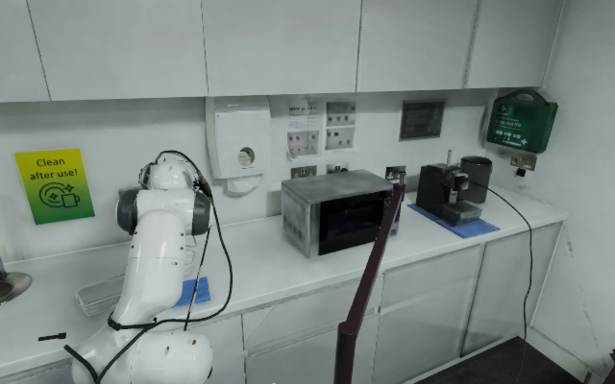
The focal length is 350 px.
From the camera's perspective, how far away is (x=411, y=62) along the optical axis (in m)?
1.50

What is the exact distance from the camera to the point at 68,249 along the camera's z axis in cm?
143.2

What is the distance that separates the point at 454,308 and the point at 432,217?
1.528 ft

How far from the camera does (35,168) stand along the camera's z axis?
1290 millimetres

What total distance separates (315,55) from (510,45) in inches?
41.95

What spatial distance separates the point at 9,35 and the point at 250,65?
2.163ft

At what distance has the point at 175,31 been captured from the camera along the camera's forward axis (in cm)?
108.8

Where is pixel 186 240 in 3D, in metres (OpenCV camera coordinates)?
(-0.534, 0.215, 1.553)

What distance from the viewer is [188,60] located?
113.2 cm

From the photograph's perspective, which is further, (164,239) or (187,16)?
(187,16)

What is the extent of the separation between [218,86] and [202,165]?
0.46 m

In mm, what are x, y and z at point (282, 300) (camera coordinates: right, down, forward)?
(-93, 400, 1286)

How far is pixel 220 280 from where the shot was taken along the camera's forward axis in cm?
128.1

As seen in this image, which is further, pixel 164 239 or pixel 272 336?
pixel 272 336

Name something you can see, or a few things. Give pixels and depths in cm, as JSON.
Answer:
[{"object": "silver microwave", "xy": [332, 202], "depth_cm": 136.2}, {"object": "drawer", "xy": [301, 320], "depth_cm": 133.1}, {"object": "mat", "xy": [460, 230], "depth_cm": 168.2}, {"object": "towel dispenser", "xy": [227, 129], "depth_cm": 141.3}, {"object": "base cabinet door", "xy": [415, 317], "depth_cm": 164.6}]

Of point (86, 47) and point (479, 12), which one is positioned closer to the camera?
point (86, 47)

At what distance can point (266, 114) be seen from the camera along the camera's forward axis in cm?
147.1

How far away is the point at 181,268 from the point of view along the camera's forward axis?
72.4 cm
